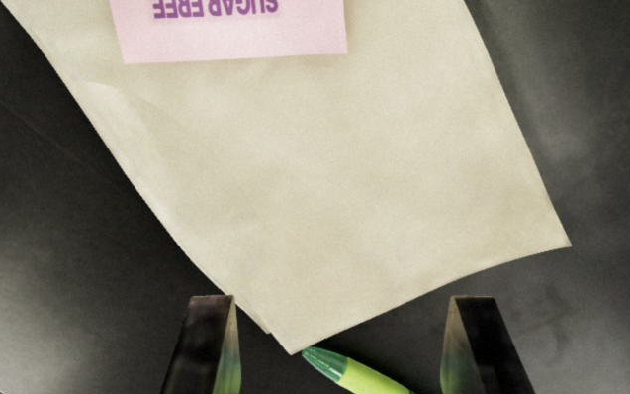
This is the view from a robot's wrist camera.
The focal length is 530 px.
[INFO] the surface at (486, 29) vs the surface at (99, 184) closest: surface at (486, 29)
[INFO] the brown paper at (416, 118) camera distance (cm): 15.5
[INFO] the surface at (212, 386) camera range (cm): 7.6
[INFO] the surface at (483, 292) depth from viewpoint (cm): 19.9
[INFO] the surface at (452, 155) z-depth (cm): 16.2
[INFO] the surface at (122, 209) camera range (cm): 17.9
